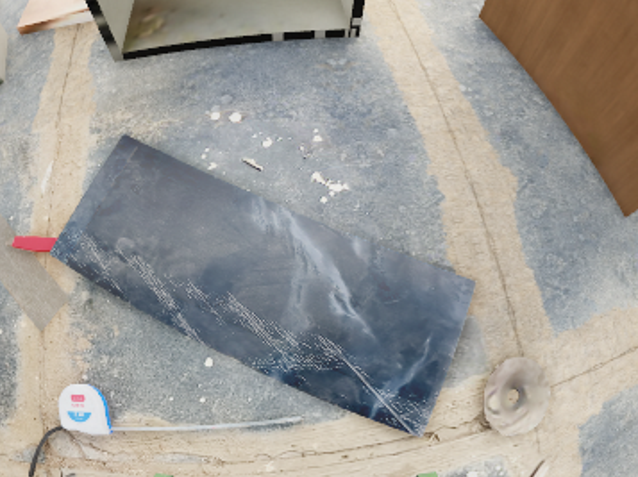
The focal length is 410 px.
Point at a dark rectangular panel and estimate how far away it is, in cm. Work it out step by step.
Location: (181, 263)
Edge pixels: (239, 362), (300, 214)
Apparent size = sqrt((300 - 239)**2 + (362 - 214)**2) = 160 px
Actual size ~ 19.8 cm
Depth = focal length * actual size / apparent size = 410 * 19.8 / 160 = 50.7 cm
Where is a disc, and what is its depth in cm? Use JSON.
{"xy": [535, 397], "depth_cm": 40.8}
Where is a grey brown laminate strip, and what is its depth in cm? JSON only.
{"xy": [33, 301], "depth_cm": 47.3}
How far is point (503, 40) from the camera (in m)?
0.656
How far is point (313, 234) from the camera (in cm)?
51.2
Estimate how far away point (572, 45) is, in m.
0.507
